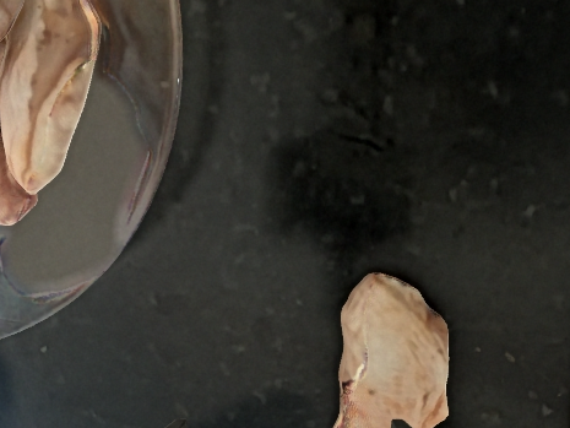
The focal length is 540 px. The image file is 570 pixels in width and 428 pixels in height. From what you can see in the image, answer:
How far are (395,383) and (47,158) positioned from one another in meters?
0.149

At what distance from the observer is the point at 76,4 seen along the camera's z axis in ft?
0.564

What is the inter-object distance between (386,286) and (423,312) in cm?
1.7

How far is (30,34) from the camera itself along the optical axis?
174mm

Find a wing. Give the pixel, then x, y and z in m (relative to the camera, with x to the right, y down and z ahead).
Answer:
[413,362], at (0.049, 0.056, 0.208)

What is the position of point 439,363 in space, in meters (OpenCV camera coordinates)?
(0.058, 0.056, 0.206)

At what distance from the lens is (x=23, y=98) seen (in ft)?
0.579

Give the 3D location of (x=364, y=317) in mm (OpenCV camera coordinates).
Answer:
(31, 39, 211)

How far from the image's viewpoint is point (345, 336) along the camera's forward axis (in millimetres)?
219

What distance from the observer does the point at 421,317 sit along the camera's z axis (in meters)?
0.205

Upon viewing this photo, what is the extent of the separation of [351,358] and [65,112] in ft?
0.454

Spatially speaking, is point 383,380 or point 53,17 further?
point 383,380

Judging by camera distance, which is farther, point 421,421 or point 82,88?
point 421,421

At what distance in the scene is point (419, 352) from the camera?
0.206 m

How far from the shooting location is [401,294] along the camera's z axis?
206mm

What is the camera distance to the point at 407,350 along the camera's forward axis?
207 mm
